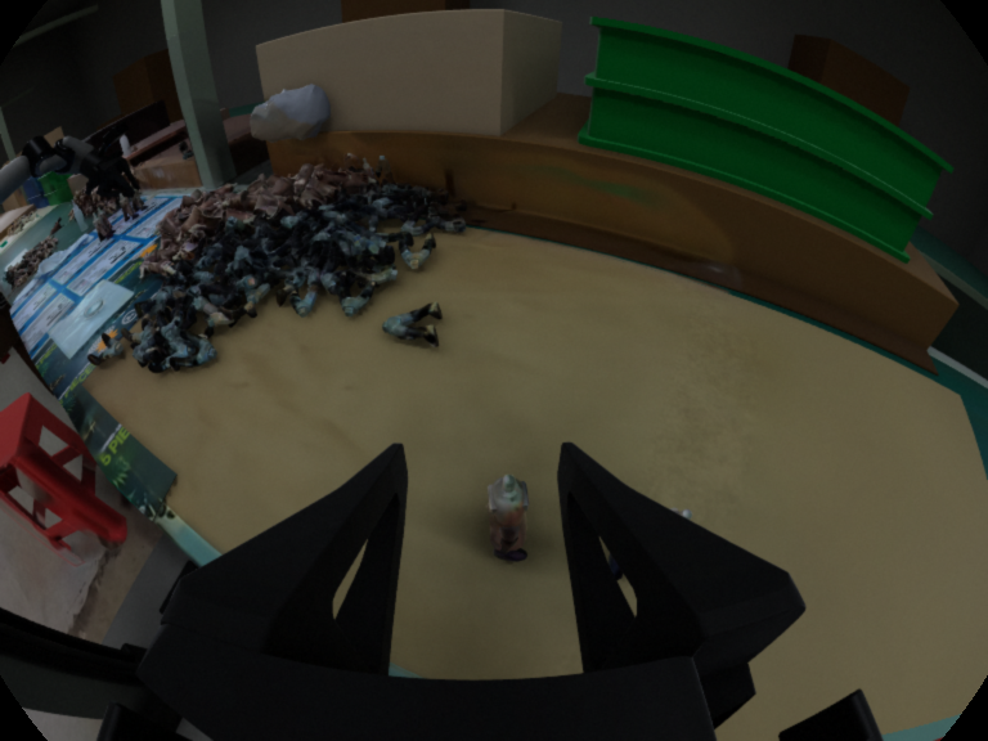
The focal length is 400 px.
What is the depth gap between the gripper fingertips and the printed sheet seen at 98,434, along the approach direction only? Answer in millimetres.
Estimated 84 mm.

fingertips—the surface at 260,512 distance? Answer in millimetres.
It measures 168 mm.

How far do the arm's fingertips sit from the surface at 638,248? Answer in millimetres.
The gap is 346 mm.

